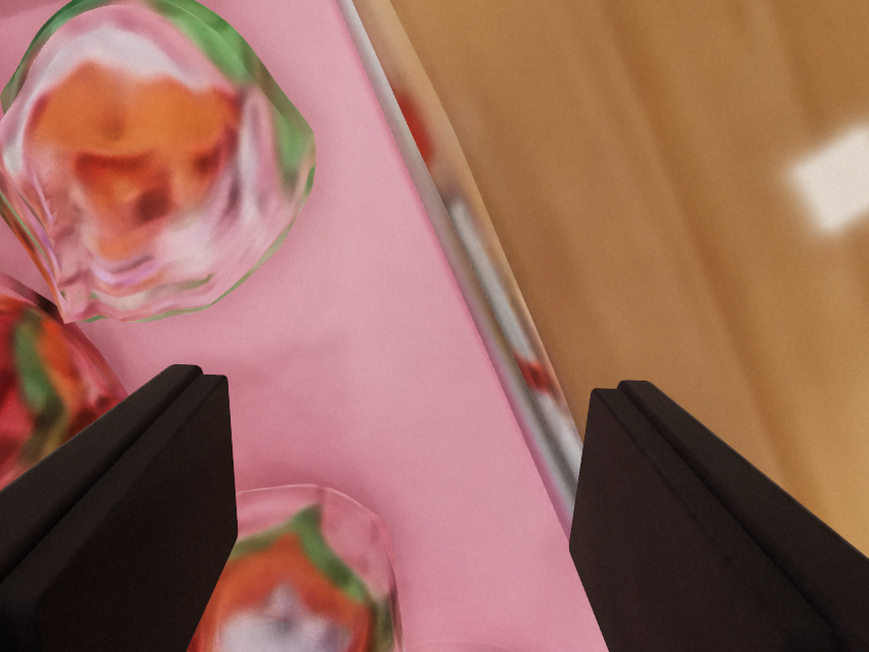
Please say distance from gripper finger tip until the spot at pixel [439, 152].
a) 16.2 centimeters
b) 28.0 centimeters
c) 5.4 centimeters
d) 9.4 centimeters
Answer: d)
